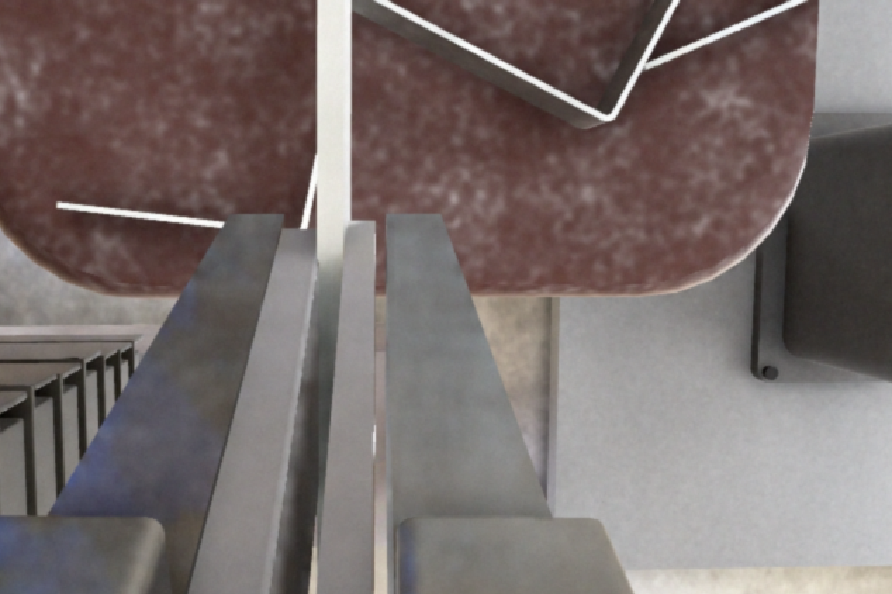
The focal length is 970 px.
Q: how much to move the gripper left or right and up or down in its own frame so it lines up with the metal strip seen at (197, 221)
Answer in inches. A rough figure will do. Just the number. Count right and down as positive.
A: [-2, 3]
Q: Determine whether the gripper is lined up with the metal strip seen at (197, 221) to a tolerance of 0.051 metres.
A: nope
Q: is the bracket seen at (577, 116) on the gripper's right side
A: yep
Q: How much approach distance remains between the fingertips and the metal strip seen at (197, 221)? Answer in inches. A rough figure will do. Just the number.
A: 9
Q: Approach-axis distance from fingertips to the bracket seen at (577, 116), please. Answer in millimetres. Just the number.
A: 241
